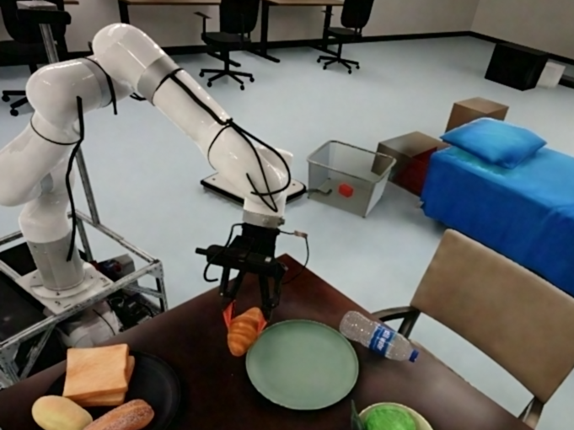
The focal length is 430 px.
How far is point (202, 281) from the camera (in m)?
2.318
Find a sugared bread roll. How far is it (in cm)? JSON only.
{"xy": [131, 418], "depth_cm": 78.3}
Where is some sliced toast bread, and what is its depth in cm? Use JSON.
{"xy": [101, 368], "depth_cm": 87.0}
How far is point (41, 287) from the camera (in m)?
1.331
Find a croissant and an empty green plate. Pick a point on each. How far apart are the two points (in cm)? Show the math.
Croissant: at (238, 335), depth ≈ 92.8 cm
Empty green plate: at (297, 348), depth ≈ 104.1 cm
Offset across the image ≈ 12.8 cm
Depth offset = 104.1 − 92.8 = 11.3 cm
Total distance = √(offset across the image² + depth offset²) = √(12.8² + 11.3²) = 17.1 cm
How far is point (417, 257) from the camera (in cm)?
276.9
